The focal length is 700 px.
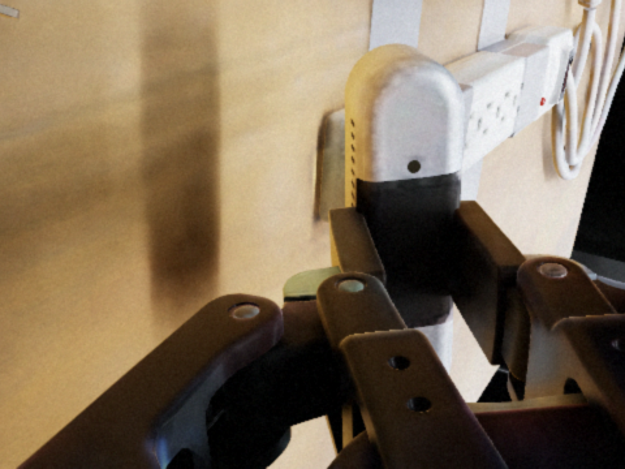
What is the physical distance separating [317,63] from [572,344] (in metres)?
0.162

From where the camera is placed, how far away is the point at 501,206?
53.2cm

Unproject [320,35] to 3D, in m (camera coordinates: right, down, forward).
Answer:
(0.003, -0.067, 0.233)

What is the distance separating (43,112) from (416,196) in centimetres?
8.1

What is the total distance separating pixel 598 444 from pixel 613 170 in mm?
927

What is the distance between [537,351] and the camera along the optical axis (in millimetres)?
113

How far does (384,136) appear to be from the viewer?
148 millimetres

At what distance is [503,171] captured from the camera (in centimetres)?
50.5

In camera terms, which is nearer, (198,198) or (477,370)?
(198,198)

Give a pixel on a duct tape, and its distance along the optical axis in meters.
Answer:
(490, 33), 0.386 meters

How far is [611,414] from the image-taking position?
83mm

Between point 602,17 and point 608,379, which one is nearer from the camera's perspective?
point 608,379

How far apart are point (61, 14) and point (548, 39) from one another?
33.0cm

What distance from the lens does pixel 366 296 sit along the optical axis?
0.376 feet

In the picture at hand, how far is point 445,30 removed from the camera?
33.1cm

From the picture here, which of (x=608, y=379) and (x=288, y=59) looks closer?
(x=608, y=379)

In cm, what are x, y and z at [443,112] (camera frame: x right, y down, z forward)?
(2.8, -2.6, 14.7)

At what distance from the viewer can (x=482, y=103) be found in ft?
1.044
